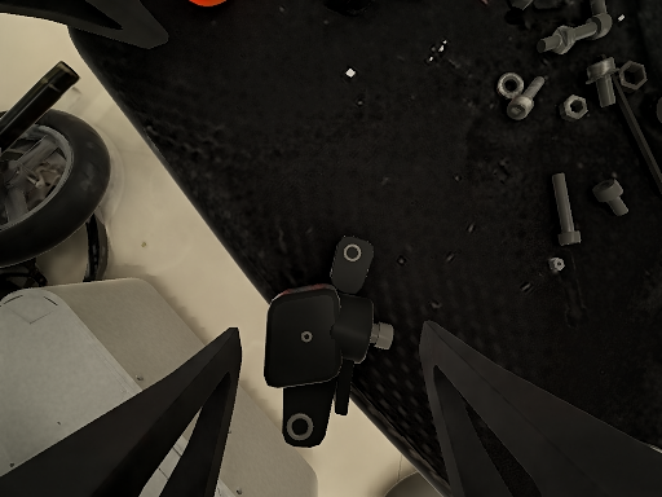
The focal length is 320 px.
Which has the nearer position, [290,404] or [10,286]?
[290,404]

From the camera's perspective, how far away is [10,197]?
0.498 m

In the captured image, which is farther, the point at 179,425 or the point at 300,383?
the point at 300,383

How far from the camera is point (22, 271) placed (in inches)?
20.71

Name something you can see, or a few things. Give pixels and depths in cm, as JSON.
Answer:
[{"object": "small silver hexagonal ring", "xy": [577, 100], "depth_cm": 15.1}, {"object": "long bolt", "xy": [566, 216], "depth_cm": 14.8}, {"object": "small wheel", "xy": [69, 198], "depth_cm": 48.3}]

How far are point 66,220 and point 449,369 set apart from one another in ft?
1.928

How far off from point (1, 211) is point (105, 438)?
0.637m

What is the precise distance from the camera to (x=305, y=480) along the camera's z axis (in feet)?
1.624

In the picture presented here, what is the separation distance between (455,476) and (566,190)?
0.132 meters

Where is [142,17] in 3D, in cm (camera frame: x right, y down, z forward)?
(-6.8, -8.3, 11.6)

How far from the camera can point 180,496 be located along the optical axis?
8.3 centimetres

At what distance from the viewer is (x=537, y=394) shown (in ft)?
0.215

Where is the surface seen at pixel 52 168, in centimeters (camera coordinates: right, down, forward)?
(-49.7, -14.2, 57.4)

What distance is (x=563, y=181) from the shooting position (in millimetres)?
149

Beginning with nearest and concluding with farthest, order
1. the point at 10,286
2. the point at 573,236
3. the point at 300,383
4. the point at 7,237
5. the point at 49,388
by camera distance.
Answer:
the point at 300,383 < the point at 573,236 < the point at 49,388 < the point at 7,237 < the point at 10,286

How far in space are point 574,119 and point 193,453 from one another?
0.204 metres

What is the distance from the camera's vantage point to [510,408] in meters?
0.062

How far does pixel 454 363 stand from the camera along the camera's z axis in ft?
0.282
